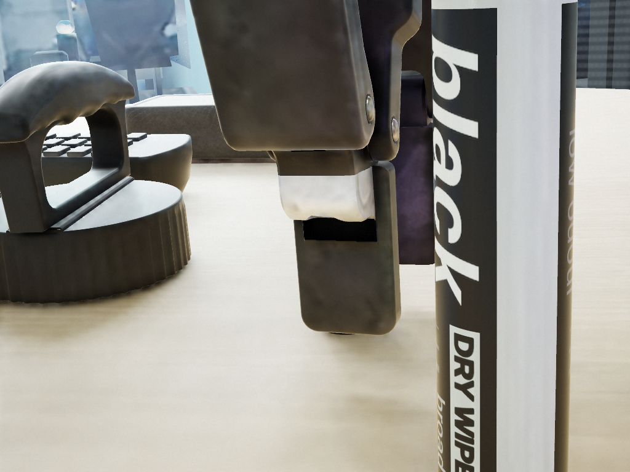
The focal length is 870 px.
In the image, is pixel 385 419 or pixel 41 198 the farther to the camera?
pixel 41 198

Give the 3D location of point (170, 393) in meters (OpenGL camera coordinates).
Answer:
(-0.032, -0.035, -0.194)

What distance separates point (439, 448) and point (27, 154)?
0.519ft

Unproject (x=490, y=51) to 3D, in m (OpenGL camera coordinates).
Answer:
(0.019, 0.020, -0.097)

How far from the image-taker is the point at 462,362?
0.359 feet

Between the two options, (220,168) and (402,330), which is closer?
(402,330)

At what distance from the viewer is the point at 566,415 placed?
11.3 cm

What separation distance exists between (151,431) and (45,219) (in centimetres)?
9.0

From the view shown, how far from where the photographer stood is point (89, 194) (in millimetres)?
275

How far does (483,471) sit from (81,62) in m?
0.208

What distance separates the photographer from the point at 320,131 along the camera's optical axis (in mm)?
153

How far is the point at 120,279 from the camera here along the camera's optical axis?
0.256 metres

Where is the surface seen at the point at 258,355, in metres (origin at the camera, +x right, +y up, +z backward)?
(-0.014, -0.029, -0.211)

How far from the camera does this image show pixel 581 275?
0.828 feet

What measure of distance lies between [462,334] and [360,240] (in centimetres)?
8.4

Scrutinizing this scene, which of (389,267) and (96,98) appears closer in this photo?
(389,267)

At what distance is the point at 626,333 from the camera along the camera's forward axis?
0.693 ft

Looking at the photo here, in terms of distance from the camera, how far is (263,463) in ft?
0.536

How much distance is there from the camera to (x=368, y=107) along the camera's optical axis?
0.155m

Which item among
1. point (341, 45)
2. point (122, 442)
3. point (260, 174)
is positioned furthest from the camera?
point (260, 174)

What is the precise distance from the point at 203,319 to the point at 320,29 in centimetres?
11.3

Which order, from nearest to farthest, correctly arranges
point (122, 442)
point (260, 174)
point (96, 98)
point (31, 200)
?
point (122, 442) → point (31, 200) → point (96, 98) → point (260, 174)
